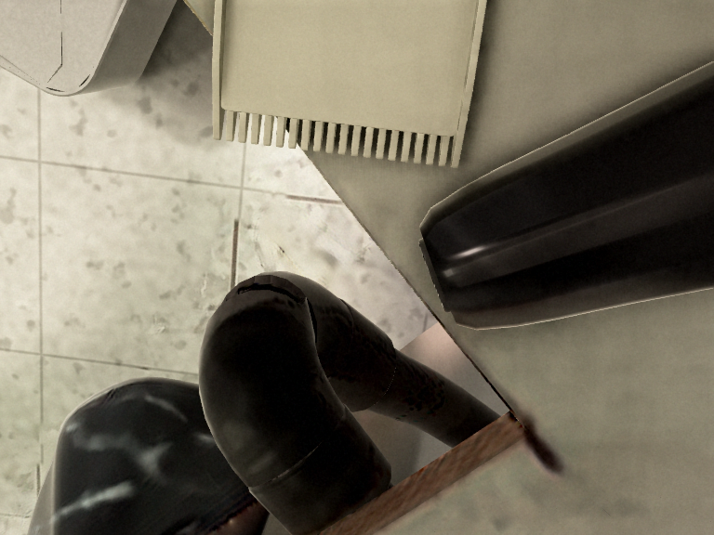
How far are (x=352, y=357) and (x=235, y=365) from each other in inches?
2.54

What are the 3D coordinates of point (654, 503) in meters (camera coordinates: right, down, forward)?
(0.068, 0.054, 0.164)

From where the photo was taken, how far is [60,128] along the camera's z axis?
1.146 m

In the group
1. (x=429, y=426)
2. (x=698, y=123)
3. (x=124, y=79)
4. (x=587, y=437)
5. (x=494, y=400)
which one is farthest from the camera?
(x=124, y=79)

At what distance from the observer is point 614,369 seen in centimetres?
15.5

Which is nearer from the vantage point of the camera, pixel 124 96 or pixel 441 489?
pixel 441 489

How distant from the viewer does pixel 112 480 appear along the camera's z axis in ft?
2.073

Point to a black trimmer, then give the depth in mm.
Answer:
(554, 252), 118 mm

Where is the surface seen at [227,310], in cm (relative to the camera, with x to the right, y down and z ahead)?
(-3.7, 1.2, 20.3)

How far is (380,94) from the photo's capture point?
0.439 feet

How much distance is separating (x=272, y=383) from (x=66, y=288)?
114.4 centimetres

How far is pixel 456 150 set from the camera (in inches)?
5.37

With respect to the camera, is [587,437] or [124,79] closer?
[587,437]

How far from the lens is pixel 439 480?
168mm

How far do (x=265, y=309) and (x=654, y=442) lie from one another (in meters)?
0.104

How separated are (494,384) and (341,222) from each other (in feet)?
3.365

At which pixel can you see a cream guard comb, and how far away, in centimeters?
(407, 43), 13.1 centimeters

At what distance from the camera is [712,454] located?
160 millimetres

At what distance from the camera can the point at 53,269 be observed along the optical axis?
3.996ft
